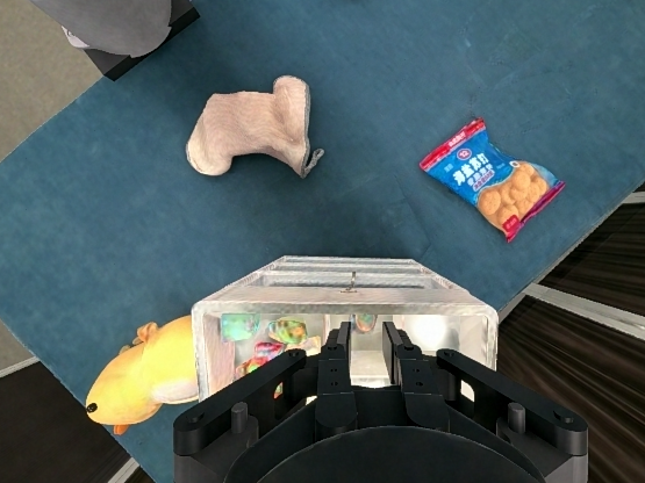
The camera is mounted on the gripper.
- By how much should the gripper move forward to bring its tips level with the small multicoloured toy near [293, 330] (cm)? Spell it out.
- three centimetres
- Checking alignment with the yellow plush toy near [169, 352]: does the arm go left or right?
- left
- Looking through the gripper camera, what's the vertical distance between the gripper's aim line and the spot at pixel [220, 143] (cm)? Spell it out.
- up: nineteen centimetres
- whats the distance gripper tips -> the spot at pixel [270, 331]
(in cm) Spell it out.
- eight centimetres
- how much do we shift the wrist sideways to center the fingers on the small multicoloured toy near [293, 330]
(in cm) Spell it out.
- left: five centimetres
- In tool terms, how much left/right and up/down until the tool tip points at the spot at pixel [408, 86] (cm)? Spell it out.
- right: eight centimetres, then up: thirty centimetres
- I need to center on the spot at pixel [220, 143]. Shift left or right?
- left
